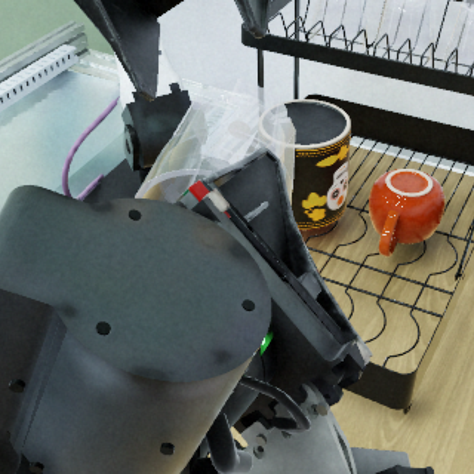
(1) Would you mind estimating how wide the orange mug seen at column 394, row 215 is? (Unit: centimeters)
Solution: 8.3
(2) farther from camera: the black wire dish rack seen at column 439, row 145 or the orange mug seen at column 394, row 215?
Solution: black wire dish rack
